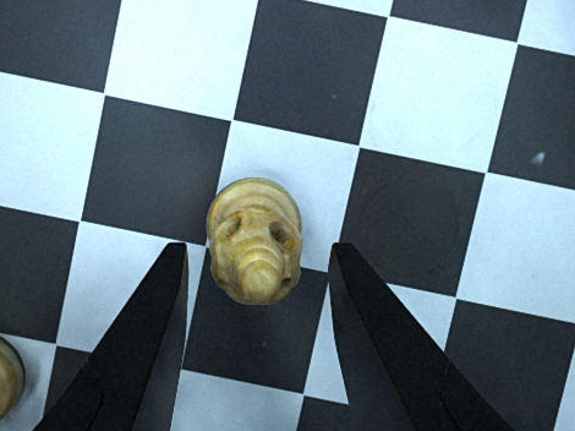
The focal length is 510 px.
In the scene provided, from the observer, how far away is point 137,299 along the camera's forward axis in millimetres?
92

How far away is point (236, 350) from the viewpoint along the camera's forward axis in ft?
0.536

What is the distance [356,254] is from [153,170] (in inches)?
2.92

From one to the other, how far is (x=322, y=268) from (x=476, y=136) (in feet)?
0.202

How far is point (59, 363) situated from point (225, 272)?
0.085 meters

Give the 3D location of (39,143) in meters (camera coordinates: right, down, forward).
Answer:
(-0.076, -0.022, 0.148)

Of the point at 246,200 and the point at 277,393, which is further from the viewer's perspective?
the point at 277,393

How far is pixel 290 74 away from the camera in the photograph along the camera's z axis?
0.153 m

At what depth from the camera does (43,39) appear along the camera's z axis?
0.144 meters

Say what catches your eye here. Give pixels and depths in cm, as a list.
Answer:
- light pawn [251,244]: 10.3 cm

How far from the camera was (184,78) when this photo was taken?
0.492 feet

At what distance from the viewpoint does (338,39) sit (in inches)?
6.03

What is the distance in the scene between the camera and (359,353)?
0.317ft

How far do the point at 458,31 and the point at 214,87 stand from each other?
0.246 feet

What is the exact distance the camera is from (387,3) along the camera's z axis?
0.153 m

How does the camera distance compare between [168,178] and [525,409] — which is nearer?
[168,178]

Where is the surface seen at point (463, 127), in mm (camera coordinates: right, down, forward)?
(53, -27, 161)
